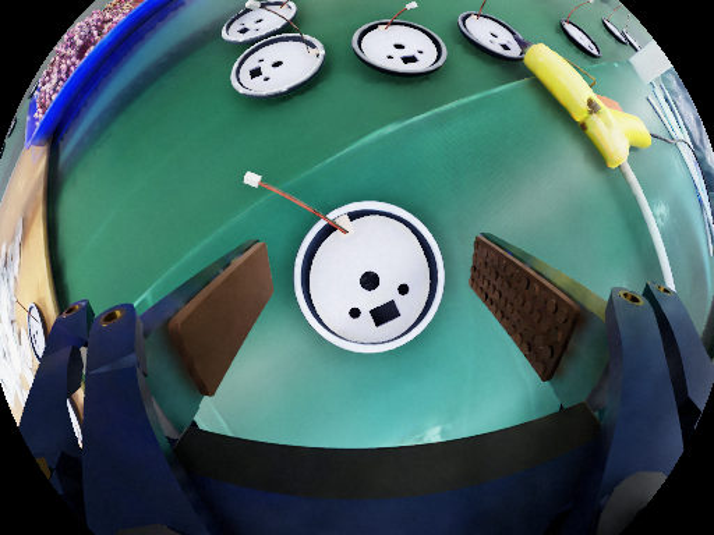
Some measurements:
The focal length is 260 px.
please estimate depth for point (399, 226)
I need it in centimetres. 11cm.
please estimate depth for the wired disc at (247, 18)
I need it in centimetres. 14cm.
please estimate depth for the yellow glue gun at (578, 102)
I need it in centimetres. 11cm.
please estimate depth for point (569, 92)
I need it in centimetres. 11cm.
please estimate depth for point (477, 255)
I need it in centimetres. 9cm.
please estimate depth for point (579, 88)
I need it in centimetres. 10cm.
